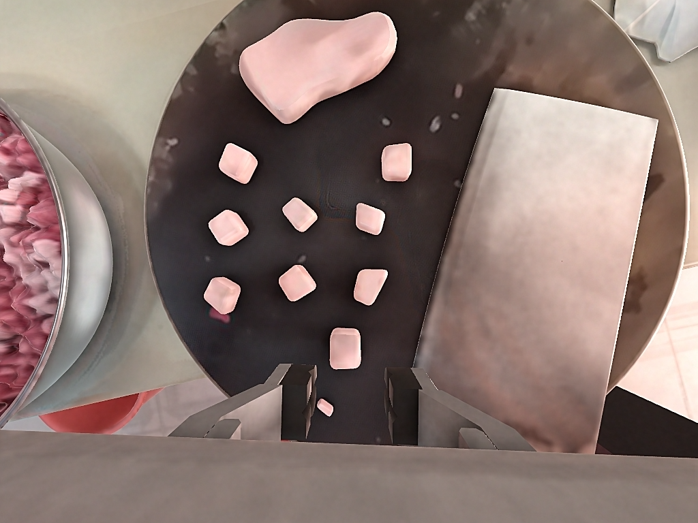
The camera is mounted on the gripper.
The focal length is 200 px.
real distance the point at (598,49) to the point at (99,57) ... 35.6 centimeters
nearest to cam (the point at (99,57)|the point at (578,442)) ... the point at (578,442)
the point at (545,384) depth from viewpoint ... 11.0 centimeters
distance camera to the pink rounded block at (347,347) ... 10.6 centimeters
the point at (230,333) distance from lens ... 11.9 centimeters
the point at (596,113) distance to camera ... 11.3 centimeters
